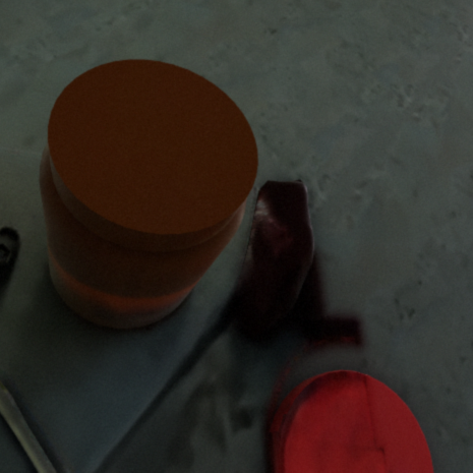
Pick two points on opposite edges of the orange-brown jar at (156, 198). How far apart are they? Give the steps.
Actual size: about 8.8 cm
Edges: (39, 175), (242, 216)
Size in the image = sqrt((242 - 39)^2 + (216 - 175)^2) = 207 px
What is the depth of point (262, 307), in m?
0.278
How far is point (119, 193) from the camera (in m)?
0.156
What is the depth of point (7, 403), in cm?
22.2
